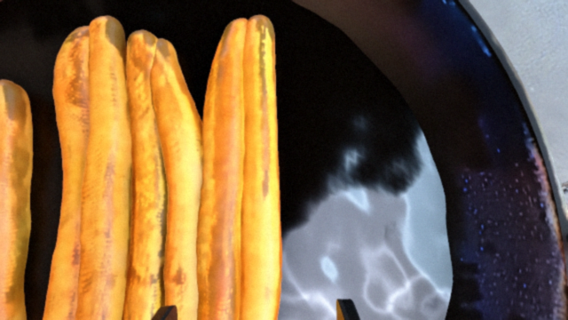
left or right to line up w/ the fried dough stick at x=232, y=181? left
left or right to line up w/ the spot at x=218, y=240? left
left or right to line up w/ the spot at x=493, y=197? right
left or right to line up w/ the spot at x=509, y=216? right
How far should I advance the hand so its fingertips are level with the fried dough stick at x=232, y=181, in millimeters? 89
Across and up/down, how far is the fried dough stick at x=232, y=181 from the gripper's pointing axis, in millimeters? left: 27, then up: 53
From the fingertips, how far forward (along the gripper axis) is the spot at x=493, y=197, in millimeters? 88
